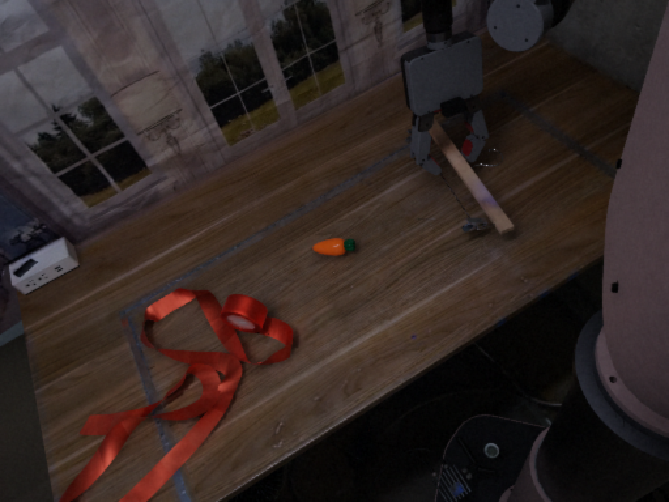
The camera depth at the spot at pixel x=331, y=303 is 1039 millimeters.
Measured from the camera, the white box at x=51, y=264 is 1184 millimeters away.
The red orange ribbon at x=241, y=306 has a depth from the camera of 972 millimeters.
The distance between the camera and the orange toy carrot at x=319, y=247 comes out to 1092 millimeters.
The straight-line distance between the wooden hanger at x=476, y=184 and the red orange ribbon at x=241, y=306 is 532 millimeters.
